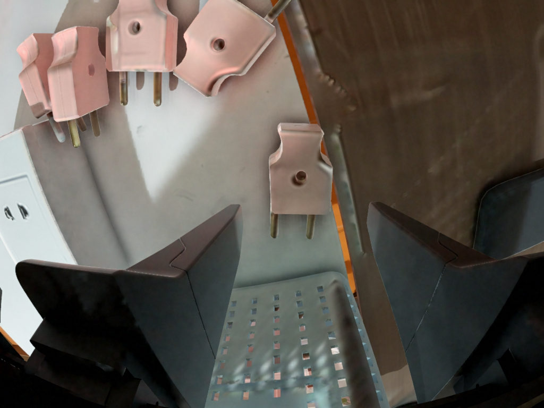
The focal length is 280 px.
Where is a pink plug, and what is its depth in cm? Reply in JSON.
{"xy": [290, 175], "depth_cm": 12.8}
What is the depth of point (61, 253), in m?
0.120
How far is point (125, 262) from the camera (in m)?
0.171
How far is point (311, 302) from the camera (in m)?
0.150
